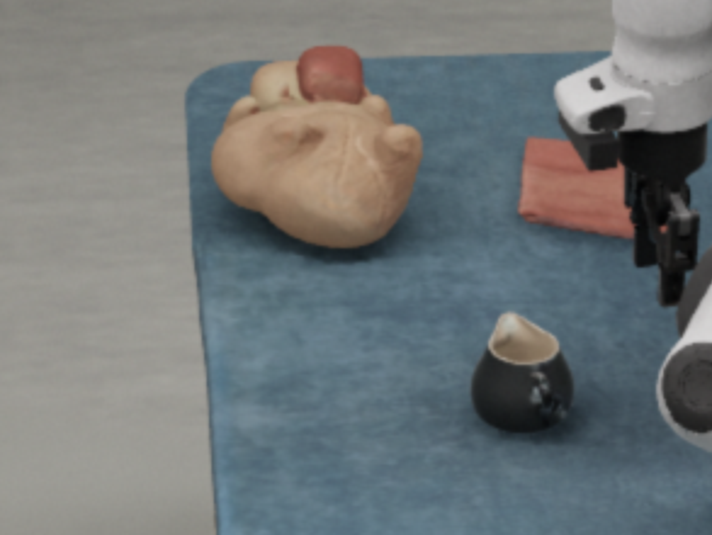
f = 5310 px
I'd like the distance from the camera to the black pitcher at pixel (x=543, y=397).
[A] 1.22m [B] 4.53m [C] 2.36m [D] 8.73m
B
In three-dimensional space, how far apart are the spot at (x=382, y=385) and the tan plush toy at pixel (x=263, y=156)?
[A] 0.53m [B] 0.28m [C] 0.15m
B
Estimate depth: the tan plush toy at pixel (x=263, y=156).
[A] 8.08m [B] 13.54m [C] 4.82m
C
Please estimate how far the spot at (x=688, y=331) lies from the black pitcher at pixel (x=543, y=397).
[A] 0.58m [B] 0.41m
B
